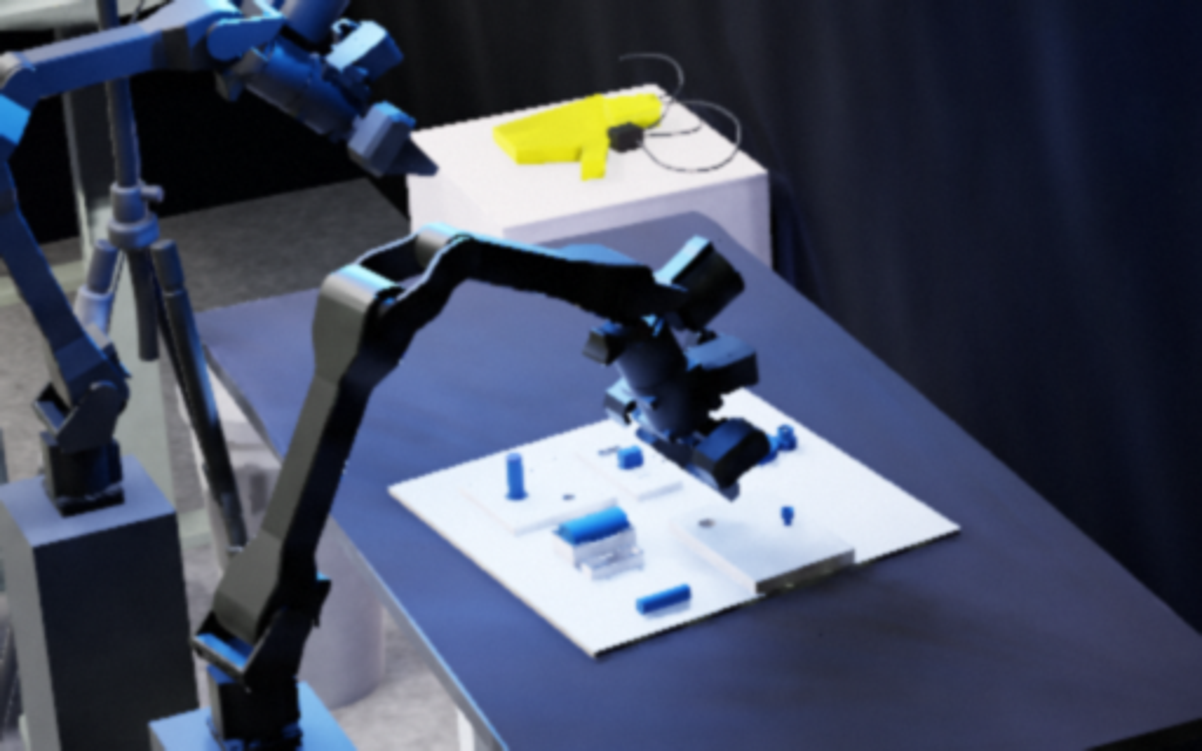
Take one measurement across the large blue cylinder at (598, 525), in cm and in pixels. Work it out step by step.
True size ~ 6.1 cm
Endpoints: (563, 537), (626, 516)
Apparent size = sqrt((626 - 563)**2 + (537 - 516)**2) = 66 px
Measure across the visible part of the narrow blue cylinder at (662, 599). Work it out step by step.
True size ~ 5.1 cm
Endpoints: (636, 608), (689, 590)
Apparent size = sqrt((689 - 636)**2 + (608 - 590)**2) = 56 px
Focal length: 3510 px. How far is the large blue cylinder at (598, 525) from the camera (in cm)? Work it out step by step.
Distance from the camera = focal length * true size / apparent size = 3510 * 6.1 / 66 = 324.4 cm
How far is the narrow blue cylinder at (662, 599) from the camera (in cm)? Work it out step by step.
Distance from the camera = focal length * true size / apparent size = 3510 * 5.1 / 56 = 319.7 cm
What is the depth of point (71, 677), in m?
3.31
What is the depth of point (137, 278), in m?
3.59
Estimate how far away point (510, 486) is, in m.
3.24
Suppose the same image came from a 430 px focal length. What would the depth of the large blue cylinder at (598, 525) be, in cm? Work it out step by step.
Distance from the camera = focal length * true size / apparent size = 430 * 6.1 / 66 = 39.7 cm
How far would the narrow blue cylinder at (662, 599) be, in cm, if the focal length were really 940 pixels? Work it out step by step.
Distance from the camera = focal length * true size / apparent size = 940 * 5.1 / 56 = 85.6 cm
